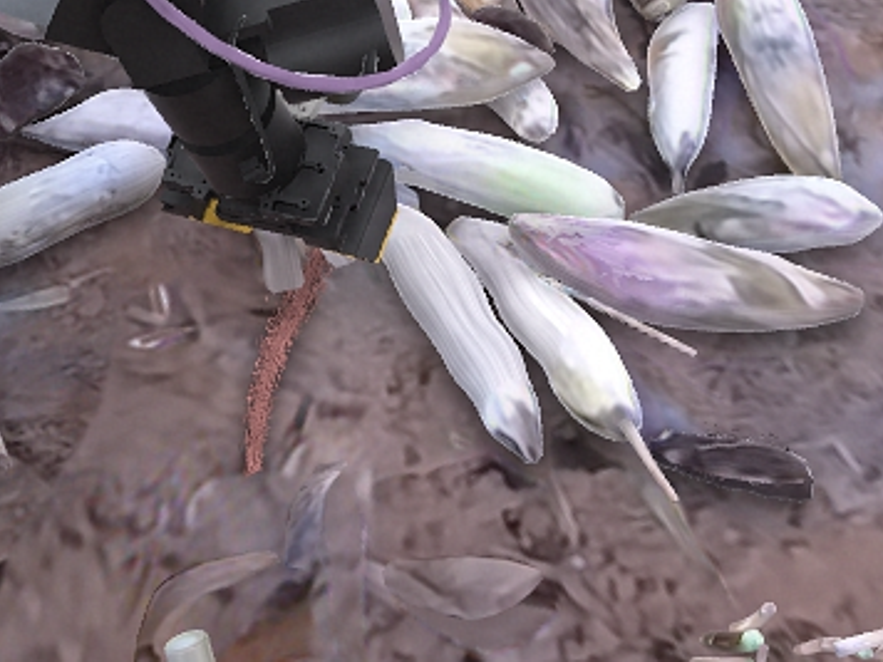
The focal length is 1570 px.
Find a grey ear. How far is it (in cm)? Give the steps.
Pixel: (792, 92)
Edge pixels: (739, 74), (813, 42)
Span in the image = √((813 - 739)² + (74 - 42)²) = 81 px
Actual span ≈ 5.9 cm
Depth = focal length × actual span / span in the image = 1570 × 5.9 / 81 = 114.4 cm
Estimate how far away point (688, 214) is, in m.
1.087
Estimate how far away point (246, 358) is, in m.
1.049
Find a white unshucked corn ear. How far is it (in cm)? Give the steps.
Pixel: (75, 204)
Edge pixels: (16, 181), (46, 247)
Span in the image = √((46 - 16)² + (247 - 181)²) = 72 px
Actual span ≈ 5.0 cm
Depth = focal length × actual span / span in the image = 1570 × 5.0 / 72 = 109.0 cm
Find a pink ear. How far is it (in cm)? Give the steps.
Pixel: (698, 269)
Edge pixels: (516, 243), (845, 319)
Span in the image = √((845 - 516)² + (319 - 243)²) = 338 px
Actual span ≈ 23.5 cm
Depth = focal length × actual span / span in the image = 1570 × 23.5 / 338 = 109.2 cm
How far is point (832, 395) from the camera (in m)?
1.050
